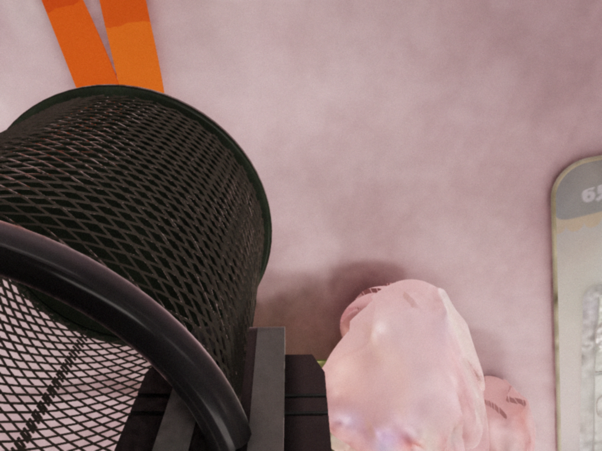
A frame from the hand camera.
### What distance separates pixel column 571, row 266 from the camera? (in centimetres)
24.2 cm

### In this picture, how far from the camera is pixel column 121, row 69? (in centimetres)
20.8 cm

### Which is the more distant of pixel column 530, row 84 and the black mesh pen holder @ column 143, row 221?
pixel column 530, row 84

